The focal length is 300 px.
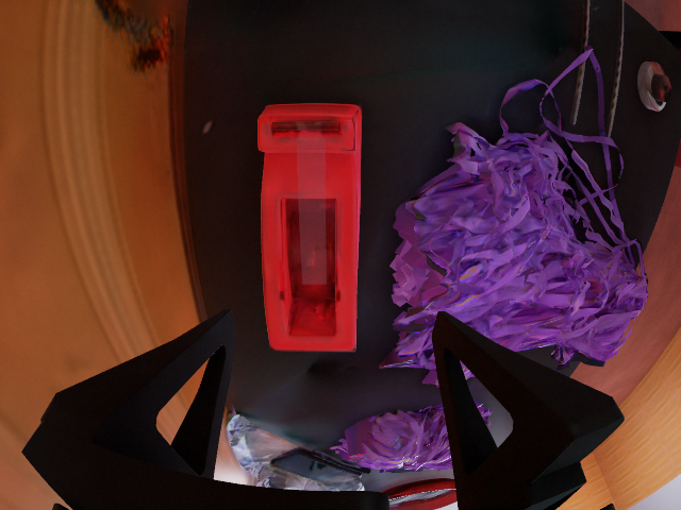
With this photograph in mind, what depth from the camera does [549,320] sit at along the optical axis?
8.29 inches

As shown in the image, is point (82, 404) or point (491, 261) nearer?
point (82, 404)

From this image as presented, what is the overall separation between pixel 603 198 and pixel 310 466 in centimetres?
55.3

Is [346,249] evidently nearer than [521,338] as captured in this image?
Yes

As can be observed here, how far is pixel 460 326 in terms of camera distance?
0.10 m

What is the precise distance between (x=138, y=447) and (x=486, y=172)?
214mm

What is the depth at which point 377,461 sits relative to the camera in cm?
32.3

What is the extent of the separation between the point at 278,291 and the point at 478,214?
0.14 meters

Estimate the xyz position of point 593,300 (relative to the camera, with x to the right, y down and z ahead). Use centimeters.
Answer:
(22.6, 4.0, 20.4)

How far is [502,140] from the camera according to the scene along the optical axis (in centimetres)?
18.3

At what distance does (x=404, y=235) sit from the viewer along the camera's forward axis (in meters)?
0.22

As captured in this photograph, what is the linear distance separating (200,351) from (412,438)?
33.4cm

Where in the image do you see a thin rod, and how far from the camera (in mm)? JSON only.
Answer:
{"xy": [612, 111], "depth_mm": 167}

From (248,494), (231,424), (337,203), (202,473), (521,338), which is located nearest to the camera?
(248,494)

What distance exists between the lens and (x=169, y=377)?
0.06 meters

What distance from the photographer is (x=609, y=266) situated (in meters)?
0.21

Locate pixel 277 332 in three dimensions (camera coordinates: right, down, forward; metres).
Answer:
(-0.040, 0.049, 0.186)

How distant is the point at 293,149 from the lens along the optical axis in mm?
134
